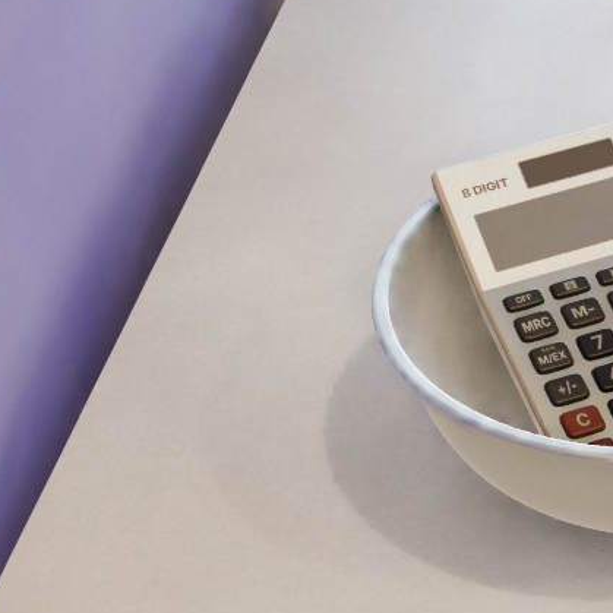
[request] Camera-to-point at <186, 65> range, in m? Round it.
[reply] 1.20 m.
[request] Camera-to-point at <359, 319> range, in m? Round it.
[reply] 1.05 m.
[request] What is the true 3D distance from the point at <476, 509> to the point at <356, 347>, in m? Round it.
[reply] 0.11 m.
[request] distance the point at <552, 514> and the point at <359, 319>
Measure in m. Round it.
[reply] 0.18 m.
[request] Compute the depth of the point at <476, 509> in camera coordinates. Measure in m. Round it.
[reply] 0.95 m.
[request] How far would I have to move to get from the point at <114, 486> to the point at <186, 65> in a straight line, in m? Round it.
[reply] 0.28 m.
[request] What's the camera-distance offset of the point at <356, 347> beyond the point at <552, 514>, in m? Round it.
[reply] 0.14 m.
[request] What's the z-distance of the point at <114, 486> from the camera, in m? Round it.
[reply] 0.98 m.
